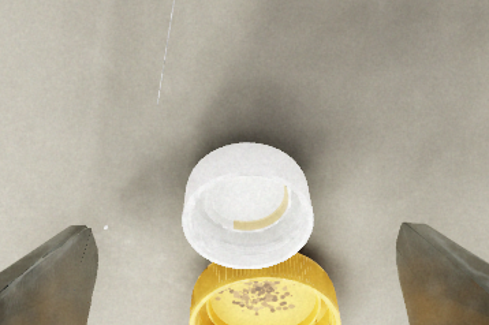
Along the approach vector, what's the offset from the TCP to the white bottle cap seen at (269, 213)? 12 mm.
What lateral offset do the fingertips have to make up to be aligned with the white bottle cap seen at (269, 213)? Right: 7 mm.
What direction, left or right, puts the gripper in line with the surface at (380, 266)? Right.
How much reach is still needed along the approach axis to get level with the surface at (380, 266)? 9 mm.
